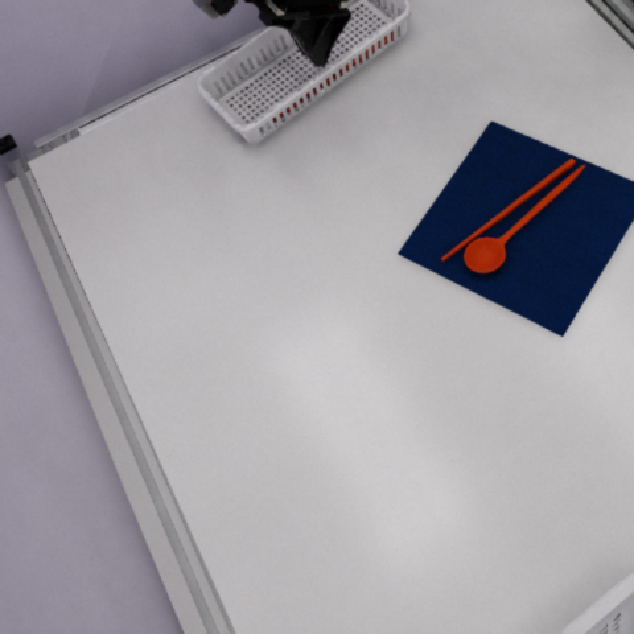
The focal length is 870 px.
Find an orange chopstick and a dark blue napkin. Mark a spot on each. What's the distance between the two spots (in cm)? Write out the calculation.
Orange chopstick: pixel (528, 194), depth ≈ 94.4 cm
Dark blue napkin: pixel (547, 263), depth ≈ 91.2 cm
Offset across the image ≈ 7.8 cm
Depth offset = 94.4 - 91.2 = 3.2 cm
Distance = √(offset across the image² + depth offset²) = √(7.8² + 3.2²) = 8.4 cm
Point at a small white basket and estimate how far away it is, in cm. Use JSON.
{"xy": [223, 107], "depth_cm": 105.4}
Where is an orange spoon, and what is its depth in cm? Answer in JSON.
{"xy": [489, 252], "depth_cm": 92.4}
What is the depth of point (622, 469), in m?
0.813
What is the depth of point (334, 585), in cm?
80.1
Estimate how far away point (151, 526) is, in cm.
86.0
